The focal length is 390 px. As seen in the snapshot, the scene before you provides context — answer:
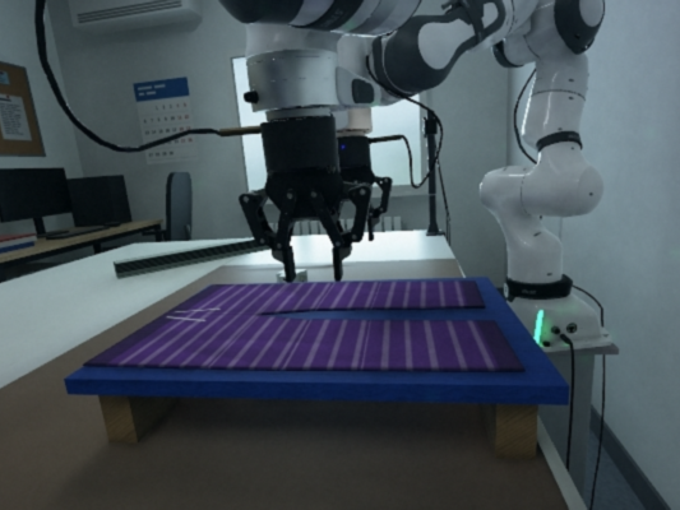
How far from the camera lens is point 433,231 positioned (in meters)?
1.682

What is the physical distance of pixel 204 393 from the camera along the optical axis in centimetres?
42.7

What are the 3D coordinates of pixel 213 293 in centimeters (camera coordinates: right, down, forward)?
(-23.0, 7.1, 71.8)

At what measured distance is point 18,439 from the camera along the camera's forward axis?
50.9 centimetres

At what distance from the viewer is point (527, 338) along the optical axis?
464 millimetres

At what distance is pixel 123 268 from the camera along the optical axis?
133.4cm

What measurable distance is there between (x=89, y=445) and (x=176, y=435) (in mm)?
105

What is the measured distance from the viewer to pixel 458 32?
59.1cm

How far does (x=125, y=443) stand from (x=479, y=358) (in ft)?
1.423

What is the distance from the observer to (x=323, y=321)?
1.800 feet

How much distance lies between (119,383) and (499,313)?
18.99 inches

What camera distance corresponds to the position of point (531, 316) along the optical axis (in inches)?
33.78

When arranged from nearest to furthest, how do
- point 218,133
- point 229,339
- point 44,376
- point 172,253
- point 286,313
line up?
point 218,133 < point 229,339 < point 286,313 < point 44,376 < point 172,253

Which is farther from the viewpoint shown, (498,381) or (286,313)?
(286,313)

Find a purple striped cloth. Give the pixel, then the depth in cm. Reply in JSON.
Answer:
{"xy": [197, 342], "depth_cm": 51.3}

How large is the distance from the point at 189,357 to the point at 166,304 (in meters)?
0.609

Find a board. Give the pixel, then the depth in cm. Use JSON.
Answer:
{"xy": [509, 400], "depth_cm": 37.7}

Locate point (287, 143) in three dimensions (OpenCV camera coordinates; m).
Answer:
(-0.048, -0.103, 0.365)

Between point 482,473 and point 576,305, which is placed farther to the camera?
point 576,305
